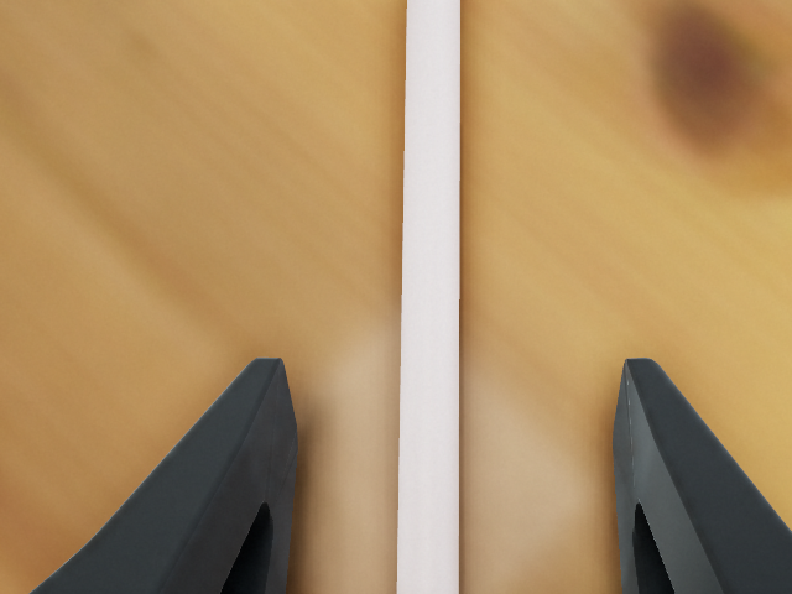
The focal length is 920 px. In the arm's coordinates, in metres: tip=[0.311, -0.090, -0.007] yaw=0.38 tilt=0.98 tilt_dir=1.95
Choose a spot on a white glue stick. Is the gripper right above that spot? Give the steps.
White glue stick: pixel (428, 111)
Spot straight below the gripper: (456, 404)
Error right in the image ~ -0.004 m
Error up in the image ~ 0.037 m
Image right, in the arm's axes = (cos(yaw), sin(yaw)) = (cos(0.38), sin(0.38)) = (0.929, 0.371)
Image up, in the arm's axes = (-sin(yaw), cos(yaw)) = (-0.371, 0.929)
Move = error right * image right + error up * image up = -0.004 * (0.929, 0.371) + 0.037 * (-0.371, 0.929) = (-0.017, 0.033) m
Target = tip + move = (0.311, -0.090) + (-0.017, 0.033) = (0.294, -0.057) m
Length of the move = sqrt((-0.017)**2 + 0.033**2) = 0.037 m
Lined up (within 0.02 m)? 0.037 >= 0.02, so no
